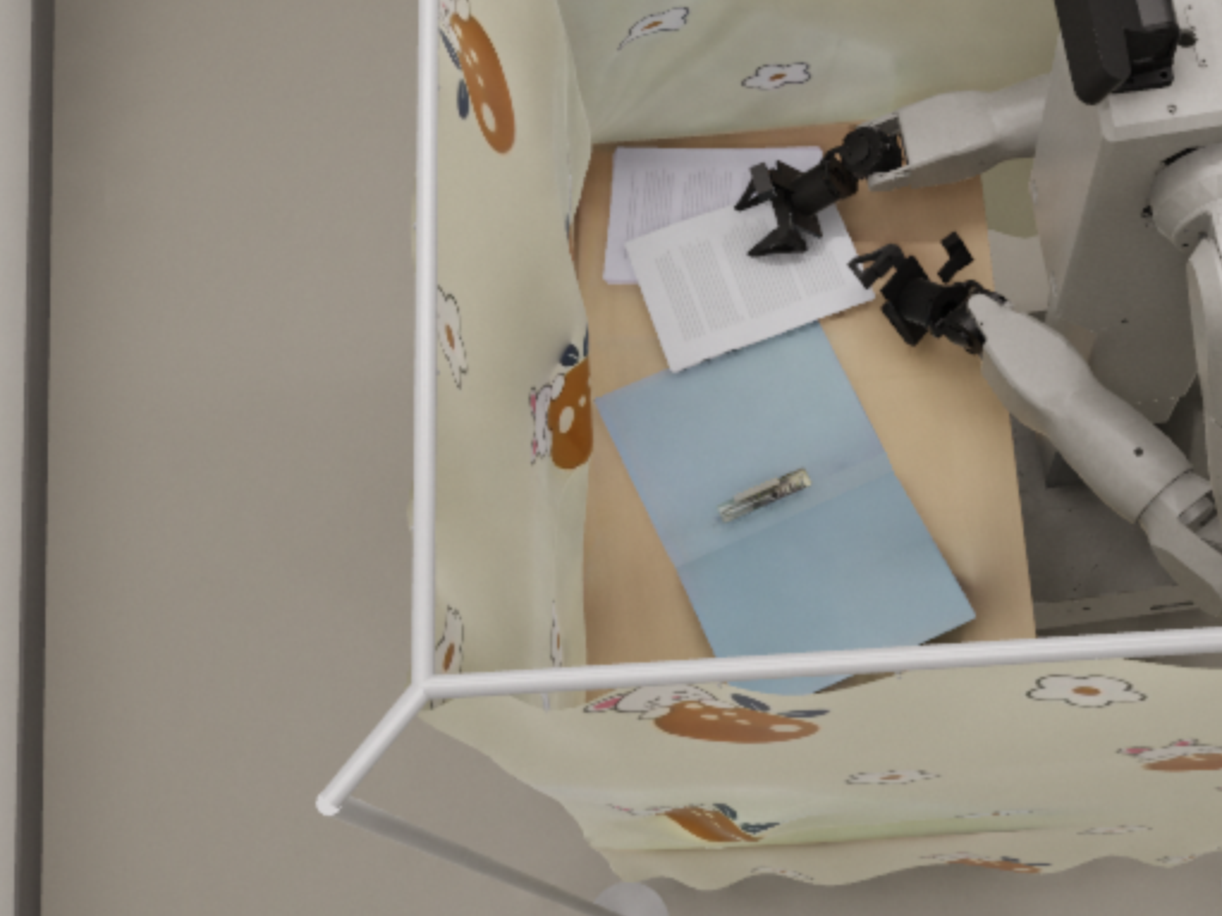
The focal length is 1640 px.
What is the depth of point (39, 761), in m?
2.953
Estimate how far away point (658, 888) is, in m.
2.773
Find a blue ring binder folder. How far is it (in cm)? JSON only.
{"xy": [795, 496], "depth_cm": 218.8}
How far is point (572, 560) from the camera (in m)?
1.930
